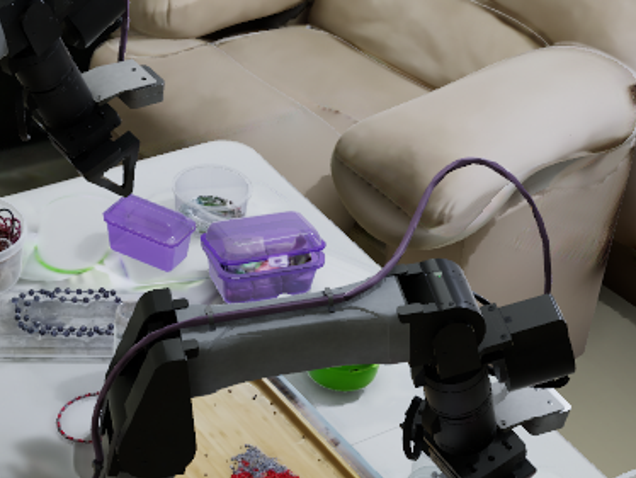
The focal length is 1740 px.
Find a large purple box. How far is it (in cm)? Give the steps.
Location: (232, 237)
Opposite edges: (209, 264), (323, 248)
Size in pixels = sqrt((323 - 209)^2 + (264 - 248)^2) = 115 px
Actual size: about 14.3 cm
Depth = focal length * actual size / size in pixels = 1740 * 14.3 / 115 = 216.4 cm
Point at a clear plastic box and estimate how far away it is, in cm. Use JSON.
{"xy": [5, 341], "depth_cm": 205.8}
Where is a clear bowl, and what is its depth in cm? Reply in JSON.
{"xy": [4, 267], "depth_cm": 211.9}
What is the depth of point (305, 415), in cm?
201.4
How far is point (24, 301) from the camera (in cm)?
211.0
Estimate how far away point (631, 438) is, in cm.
326.1
